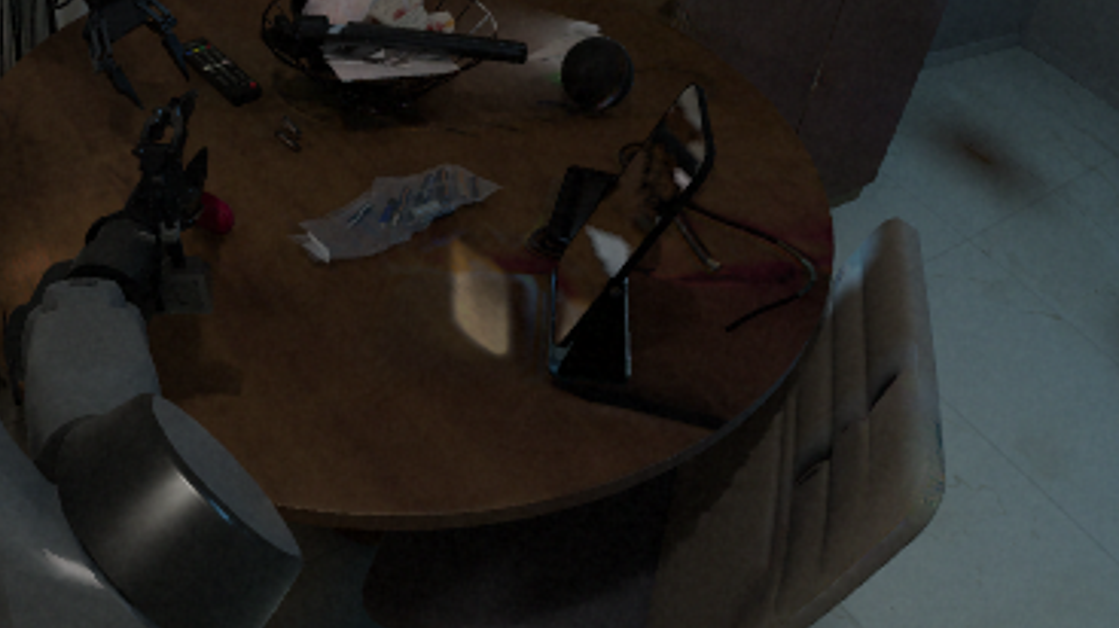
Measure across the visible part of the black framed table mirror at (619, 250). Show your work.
Physical size ≈ 28.7 cm
Opposite edges: (570, 377), (683, 88)
Size in the image = √((683 − 570)² + (377 − 88)²) = 310 px
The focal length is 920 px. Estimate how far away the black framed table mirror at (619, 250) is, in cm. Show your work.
Distance from the camera = focal length × physical size ÷ size in the image = 920 × 28.7 ÷ 310 = 85.2 cm
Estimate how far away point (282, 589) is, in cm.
29.4
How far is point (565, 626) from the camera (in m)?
0.996
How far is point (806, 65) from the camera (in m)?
1.998
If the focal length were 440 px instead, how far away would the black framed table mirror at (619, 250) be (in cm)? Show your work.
Distance from the camera = focal length × physical size ÷ size in the image = 440 × 28.7 ÷ 310 = 40.7 cm
